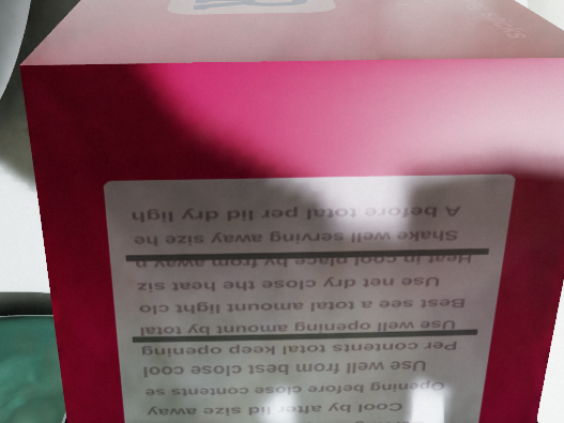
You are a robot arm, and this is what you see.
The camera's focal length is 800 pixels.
- viewer distance to pixel column 65, row 85 (inches): 3
- distance camera to pixel column 448, row 70 (inches): 4
- sensor-to-pixel column 156, row 159 distance (inches): 4
